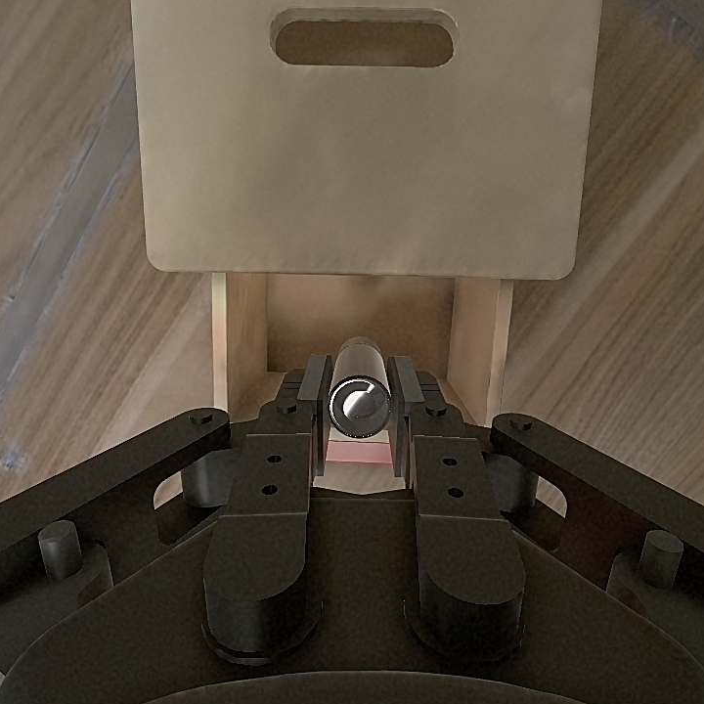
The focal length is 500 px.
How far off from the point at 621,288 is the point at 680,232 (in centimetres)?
4.3

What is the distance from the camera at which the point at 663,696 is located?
0.174 ft

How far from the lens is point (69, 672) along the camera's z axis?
5.5 centimetres

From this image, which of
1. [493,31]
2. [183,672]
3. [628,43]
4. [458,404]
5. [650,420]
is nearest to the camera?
[183,672]

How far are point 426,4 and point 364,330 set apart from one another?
15.5 centimetres

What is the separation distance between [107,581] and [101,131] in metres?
0.267

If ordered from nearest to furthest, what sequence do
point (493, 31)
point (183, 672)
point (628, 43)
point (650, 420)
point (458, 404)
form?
1. point (183, 672)
2. point (493, 31)
3. point (458, 404)
4. point (628, 43)
5. point (650, 420)

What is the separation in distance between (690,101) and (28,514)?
1.100ft

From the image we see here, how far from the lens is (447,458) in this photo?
8.7 centimetres

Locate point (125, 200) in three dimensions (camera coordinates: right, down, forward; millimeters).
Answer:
(-126, -84, 279)

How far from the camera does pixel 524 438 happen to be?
10.4cm

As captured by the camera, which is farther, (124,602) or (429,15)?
(429,15)

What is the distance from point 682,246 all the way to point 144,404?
0.324 meters

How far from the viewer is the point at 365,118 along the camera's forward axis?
164 mm

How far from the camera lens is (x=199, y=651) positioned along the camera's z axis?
2.26 inches

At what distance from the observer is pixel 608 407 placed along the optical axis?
29.5cm

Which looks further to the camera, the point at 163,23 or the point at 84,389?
the point at 84,389

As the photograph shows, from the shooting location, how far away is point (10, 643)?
0.215 feet

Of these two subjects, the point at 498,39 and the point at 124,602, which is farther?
the point at 498,39

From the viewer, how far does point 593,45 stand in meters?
0.159

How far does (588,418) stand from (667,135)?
162 mm

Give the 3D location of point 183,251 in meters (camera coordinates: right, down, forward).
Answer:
(-0.058, -0.035, 0.174)

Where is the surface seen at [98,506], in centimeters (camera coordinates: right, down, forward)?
(-4.3, 2.6, 8.4)
